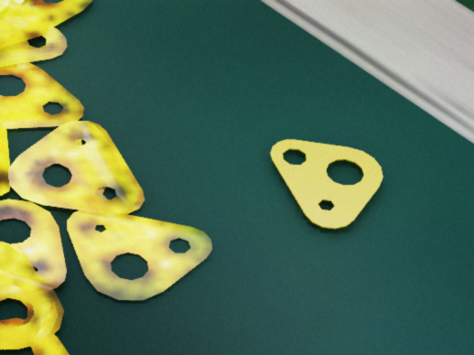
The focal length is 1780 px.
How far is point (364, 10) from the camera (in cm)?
42.3
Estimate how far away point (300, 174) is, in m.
0.380
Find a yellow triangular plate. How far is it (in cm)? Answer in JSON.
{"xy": [345, 199], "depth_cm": 37.7}
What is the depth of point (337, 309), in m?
0.357
